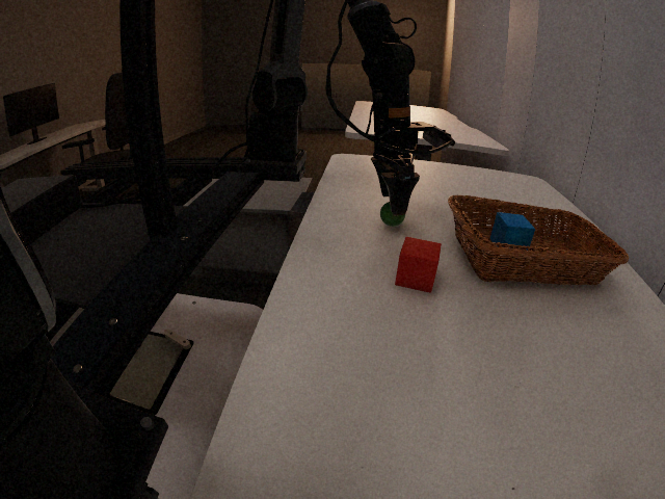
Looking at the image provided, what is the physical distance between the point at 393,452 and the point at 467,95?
219.9cm

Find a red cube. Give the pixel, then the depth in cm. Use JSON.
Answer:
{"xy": [409, 271], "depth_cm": 41.1}

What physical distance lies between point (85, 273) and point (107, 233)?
0.115 metres

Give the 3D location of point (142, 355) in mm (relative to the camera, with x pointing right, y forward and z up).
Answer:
(-410, 615, -228)

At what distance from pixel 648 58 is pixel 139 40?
0.884 m

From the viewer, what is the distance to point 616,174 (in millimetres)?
552

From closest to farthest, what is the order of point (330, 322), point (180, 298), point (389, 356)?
point (389, 356), point (330, 322), point (180, 298)

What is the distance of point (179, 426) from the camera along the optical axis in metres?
0.488

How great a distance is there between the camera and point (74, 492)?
0.319ft

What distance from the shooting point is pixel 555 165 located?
0.850m

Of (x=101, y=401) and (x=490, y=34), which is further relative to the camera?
(x=490, y=34)

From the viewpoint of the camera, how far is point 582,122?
68.2cm

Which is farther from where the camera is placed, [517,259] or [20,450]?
[517,259]

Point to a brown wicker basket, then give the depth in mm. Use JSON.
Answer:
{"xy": [549, 263], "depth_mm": 403}

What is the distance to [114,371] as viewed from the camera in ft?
0.784

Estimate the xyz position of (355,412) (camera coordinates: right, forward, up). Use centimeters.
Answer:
(2.0, 26.7, -14.2)

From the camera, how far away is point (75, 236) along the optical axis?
0.437 m

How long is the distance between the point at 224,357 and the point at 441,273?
46.0 centimetres

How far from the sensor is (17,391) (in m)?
0.079
